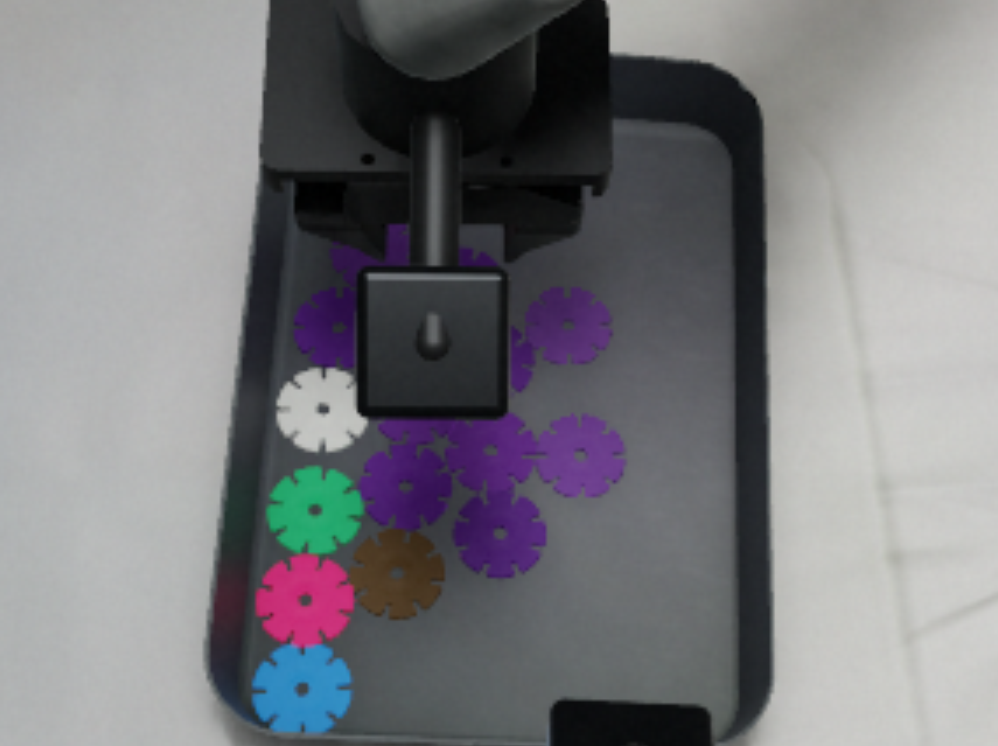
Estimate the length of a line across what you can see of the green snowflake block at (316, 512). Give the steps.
Physical span: about 3.2 cm
Edges: (283, 479), (346, 542)
Span in the image = sqrt((346 - 283)^2 + (542 - 479)^2) = 89 px
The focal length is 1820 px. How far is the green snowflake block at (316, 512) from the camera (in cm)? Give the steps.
Depth = focal length * physical span / span in the image = 1820 * 3.2 / 89 = 65.4 cm
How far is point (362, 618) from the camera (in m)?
0.624
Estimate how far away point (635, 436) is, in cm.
66.6
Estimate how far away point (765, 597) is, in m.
0.616
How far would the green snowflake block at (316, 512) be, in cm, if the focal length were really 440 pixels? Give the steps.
Depth = focal length * physical span / span in the image = 440 * 3.2 / 89 = 15.8 cm
